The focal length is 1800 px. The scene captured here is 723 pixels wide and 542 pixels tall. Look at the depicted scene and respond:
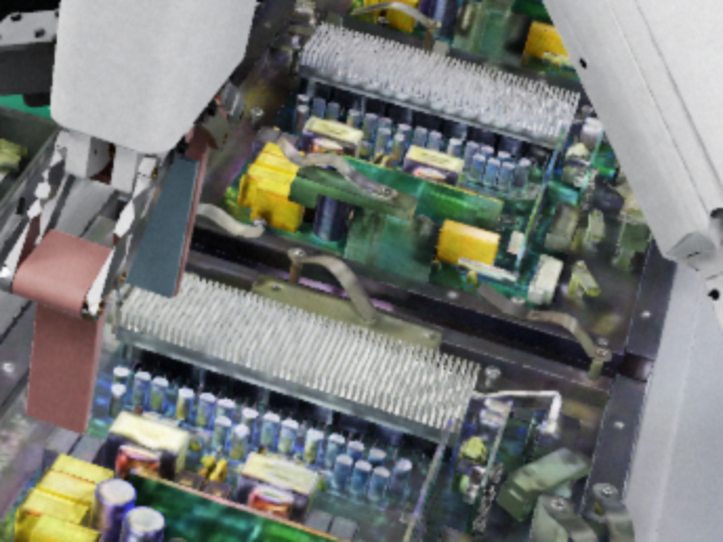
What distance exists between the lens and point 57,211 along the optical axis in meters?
0.556

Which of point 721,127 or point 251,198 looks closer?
point 721,127

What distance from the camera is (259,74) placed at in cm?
119.0

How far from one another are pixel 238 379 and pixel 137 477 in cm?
11.9

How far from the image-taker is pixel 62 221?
38.57 inches

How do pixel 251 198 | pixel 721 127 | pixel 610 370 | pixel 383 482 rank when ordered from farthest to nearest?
pixel 251 198, pixel 610 370, pixel 383 482, pixel 721 127

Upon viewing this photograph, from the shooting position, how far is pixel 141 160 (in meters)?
0.544

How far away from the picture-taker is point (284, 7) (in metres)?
1.245

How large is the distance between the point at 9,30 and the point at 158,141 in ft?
0.250

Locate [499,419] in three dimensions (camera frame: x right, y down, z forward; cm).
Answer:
(6.7, 7.2, 87.7)

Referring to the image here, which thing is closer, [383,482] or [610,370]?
[383,482]

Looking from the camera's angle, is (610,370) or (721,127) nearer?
(721,127)

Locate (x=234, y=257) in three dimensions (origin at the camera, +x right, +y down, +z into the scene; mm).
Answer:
(-71, -8, 1009)

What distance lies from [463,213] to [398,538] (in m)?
0.264

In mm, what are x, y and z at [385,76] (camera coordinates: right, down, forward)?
(15, -122, 1137)

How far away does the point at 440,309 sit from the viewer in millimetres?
993

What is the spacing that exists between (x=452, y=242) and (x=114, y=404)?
0.254 m

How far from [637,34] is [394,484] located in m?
0.419

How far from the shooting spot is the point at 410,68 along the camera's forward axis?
1157 mm

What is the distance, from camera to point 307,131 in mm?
1086

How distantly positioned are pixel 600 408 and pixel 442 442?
0.143 m

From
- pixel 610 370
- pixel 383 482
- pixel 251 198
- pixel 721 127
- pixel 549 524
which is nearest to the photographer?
pixel 721 127

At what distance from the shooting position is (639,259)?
1.085 m
